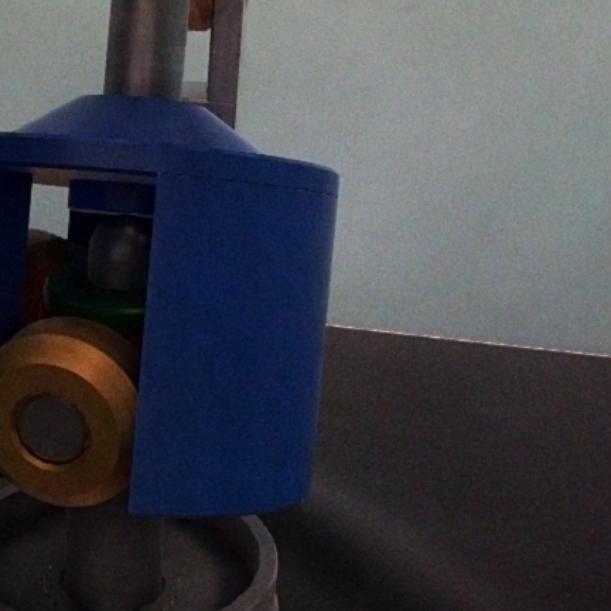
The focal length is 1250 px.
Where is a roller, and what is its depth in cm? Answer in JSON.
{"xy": [94, 383], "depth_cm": 16.2}
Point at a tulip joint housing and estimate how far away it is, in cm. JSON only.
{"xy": [276, 242], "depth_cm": 17.0}
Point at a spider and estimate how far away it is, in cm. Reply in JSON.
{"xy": [38, 426], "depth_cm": 16.7}
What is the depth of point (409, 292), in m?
0.566
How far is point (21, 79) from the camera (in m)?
0.565
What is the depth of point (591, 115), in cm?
52.4
